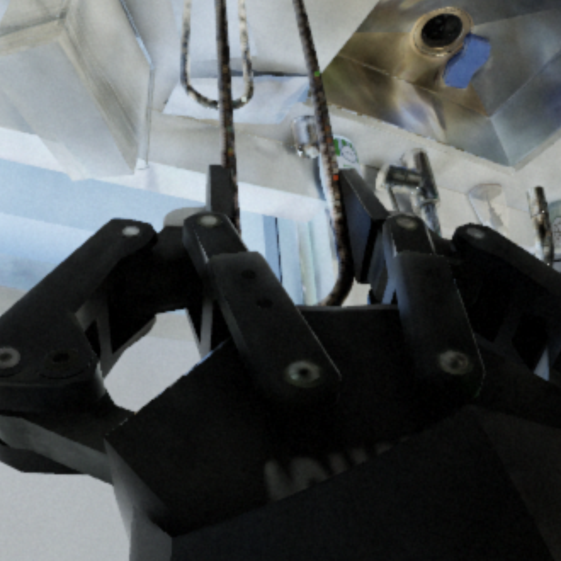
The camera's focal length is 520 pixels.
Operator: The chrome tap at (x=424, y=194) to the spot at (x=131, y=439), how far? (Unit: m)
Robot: approx. 0.869 m
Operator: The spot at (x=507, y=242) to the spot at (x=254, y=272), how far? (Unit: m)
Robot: approx. 0.071 m
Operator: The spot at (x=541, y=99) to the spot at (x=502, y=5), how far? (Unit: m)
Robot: approx. 0.253 m
